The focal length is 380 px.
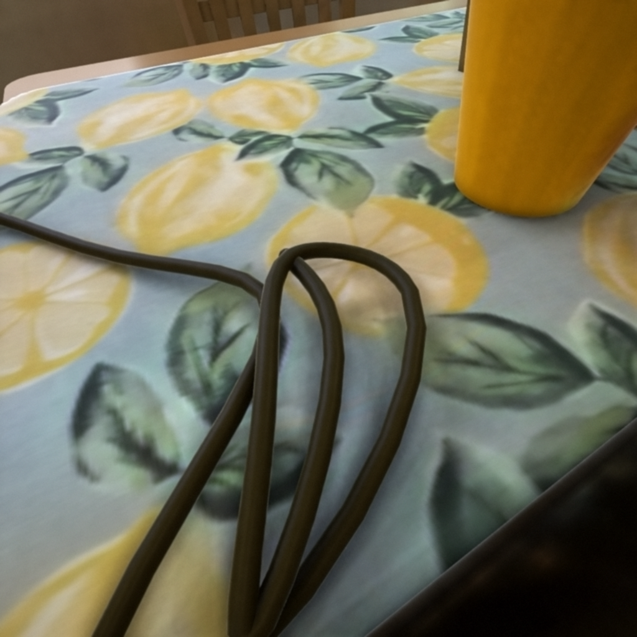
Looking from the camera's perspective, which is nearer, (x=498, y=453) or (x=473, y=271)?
(x=498, y=453)

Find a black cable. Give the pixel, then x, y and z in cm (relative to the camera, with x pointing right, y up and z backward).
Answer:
[287,580], at (-0.5, -4.5, -6.5)

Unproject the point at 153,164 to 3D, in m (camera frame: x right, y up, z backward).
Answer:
(-0.082, 0.076, -0.188)

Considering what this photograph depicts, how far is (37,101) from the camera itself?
251 mm

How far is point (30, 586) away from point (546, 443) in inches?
4.54

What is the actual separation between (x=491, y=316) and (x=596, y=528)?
62 mm

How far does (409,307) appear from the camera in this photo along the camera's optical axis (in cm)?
10.1

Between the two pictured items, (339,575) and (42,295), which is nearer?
(339,575)

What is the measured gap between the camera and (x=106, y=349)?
0.375ft

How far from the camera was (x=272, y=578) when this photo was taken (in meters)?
0.065

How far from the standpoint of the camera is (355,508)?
76mm

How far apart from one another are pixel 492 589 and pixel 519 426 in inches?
1.63

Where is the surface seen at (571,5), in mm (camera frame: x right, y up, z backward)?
(64, 79, -96)

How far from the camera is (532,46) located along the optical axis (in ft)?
0.350

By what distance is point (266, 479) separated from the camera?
7.1 centimetres

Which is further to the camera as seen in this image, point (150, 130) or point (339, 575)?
point (150, 130)

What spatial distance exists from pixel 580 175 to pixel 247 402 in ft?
0.447

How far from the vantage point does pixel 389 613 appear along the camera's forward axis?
0.234 ft
